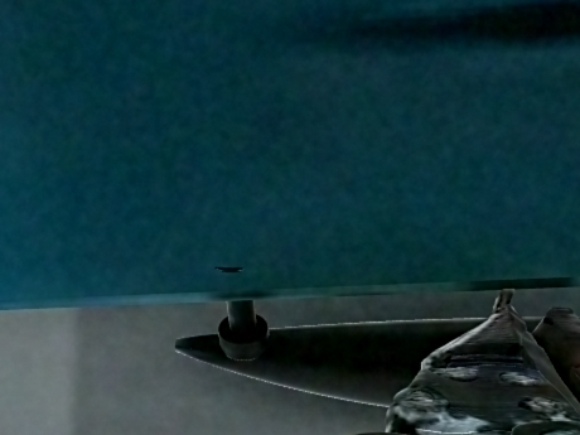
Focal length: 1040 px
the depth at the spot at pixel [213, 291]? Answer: 0.188 m
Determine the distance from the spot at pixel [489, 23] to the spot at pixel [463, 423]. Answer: 0.132 m
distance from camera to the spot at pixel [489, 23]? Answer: 0.235 m
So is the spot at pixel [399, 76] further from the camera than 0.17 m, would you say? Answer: Yes
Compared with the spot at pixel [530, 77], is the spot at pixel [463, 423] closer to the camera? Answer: Yes
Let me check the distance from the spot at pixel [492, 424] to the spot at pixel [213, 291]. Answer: 0.074 m
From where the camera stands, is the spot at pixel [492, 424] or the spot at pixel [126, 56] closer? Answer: The spot at pixel [492, 424]
